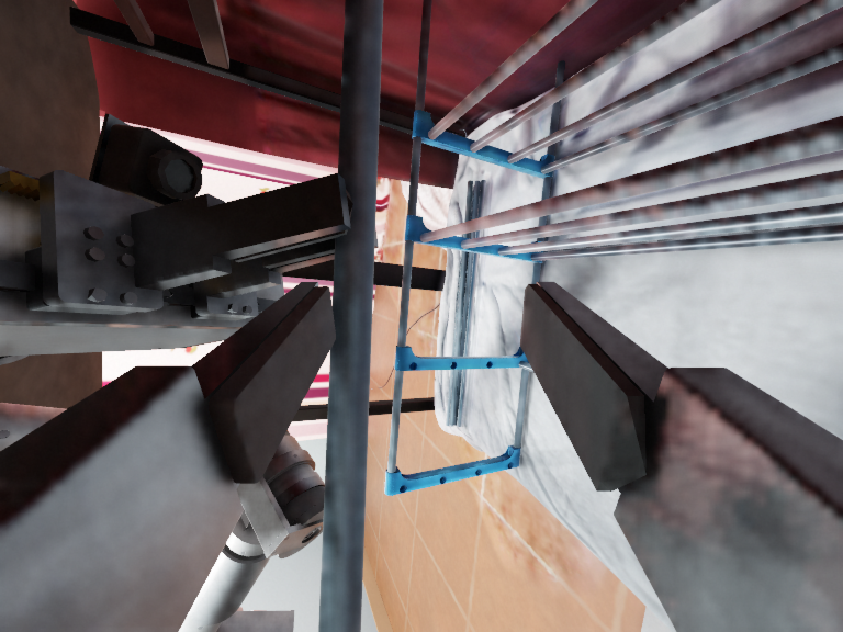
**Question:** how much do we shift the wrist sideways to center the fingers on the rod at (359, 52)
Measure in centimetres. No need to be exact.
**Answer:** 2 cm to the left.

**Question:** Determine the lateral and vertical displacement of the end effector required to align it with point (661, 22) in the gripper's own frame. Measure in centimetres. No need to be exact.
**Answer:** 18 cm to the right, 13 cm up.

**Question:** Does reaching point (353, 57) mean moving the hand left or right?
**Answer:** Left.

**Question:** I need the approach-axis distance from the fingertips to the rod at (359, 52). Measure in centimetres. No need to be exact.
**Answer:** 5 cm.

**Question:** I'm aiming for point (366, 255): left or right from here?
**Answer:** Left.

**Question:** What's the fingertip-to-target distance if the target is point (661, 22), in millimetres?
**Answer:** 330 mm.

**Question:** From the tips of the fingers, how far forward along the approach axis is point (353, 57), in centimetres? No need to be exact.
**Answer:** 5 cm.

